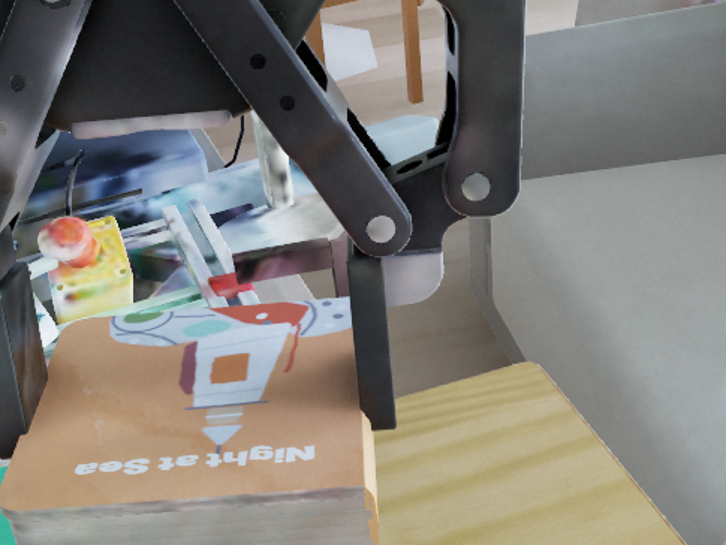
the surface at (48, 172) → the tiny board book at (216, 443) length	0.921 meters.
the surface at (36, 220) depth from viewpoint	1.030 meters.
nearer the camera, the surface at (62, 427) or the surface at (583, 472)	The surface at (62, 427).
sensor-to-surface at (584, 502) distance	0.412 meters.
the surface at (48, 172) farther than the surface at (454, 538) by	0.698 meters.
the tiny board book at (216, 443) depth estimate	0.229 meters.
